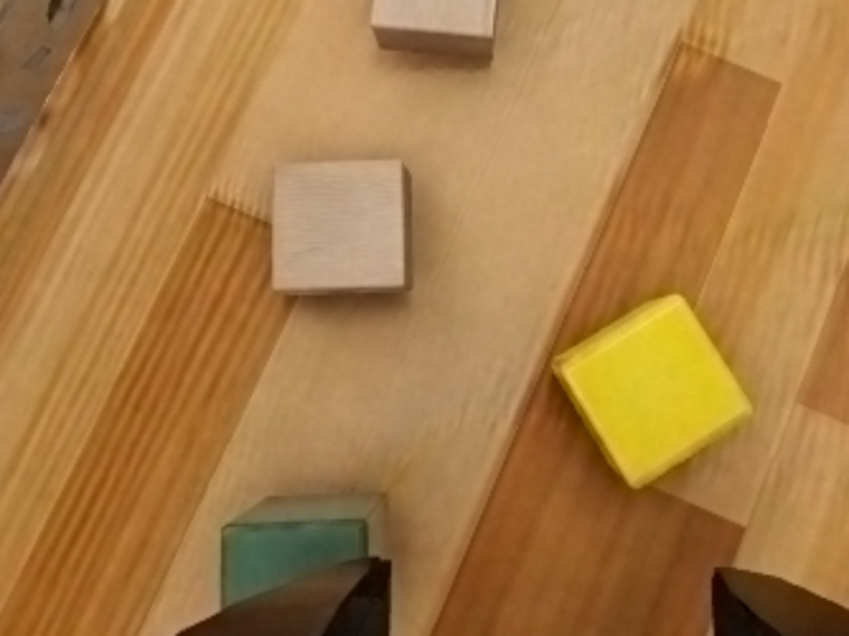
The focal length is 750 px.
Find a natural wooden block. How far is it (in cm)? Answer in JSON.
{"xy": [334, 212], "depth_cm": 17.2}
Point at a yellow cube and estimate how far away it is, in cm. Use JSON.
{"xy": [644, 367], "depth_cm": 15.4}
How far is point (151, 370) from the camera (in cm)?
18.2
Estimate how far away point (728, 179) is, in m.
0.190
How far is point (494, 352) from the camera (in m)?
0.183
